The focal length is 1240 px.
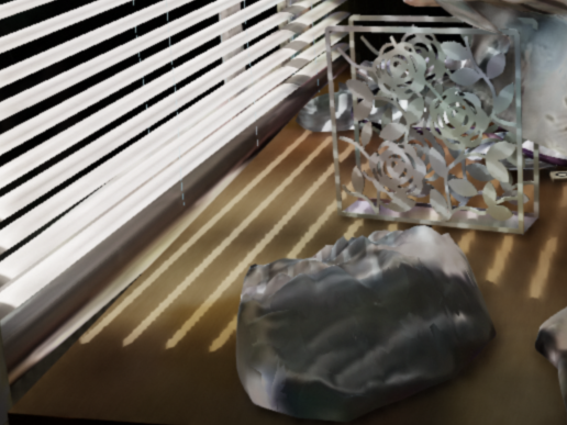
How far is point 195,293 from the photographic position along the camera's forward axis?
87.8 centimetres

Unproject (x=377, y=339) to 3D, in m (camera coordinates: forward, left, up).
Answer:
(0.705, -0.053, -0.072)

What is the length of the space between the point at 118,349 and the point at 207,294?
9.8 centimetres

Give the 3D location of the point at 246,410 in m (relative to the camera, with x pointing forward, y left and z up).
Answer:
(0.708, 0.021, -0.113)

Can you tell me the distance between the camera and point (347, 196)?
1.060 metres

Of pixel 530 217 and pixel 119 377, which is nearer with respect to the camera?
pixel 119 377

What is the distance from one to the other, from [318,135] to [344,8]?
46.2cm

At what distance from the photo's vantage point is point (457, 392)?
71.1 cm

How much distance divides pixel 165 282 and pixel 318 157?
1.035 ft

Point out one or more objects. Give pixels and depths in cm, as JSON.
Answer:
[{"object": "white patterned square panel", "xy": [468, 219], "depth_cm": 97.6}]

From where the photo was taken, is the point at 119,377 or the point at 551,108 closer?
the point at 119,377

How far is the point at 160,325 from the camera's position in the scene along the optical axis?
2.722 feet

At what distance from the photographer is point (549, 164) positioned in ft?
3.542

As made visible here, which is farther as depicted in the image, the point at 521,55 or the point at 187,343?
the point at 521,55

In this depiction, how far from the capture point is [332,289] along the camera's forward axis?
0.721 m

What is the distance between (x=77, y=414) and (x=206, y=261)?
24.0 centimetres

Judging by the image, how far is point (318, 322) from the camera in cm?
71.3

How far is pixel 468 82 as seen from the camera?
0.916 m
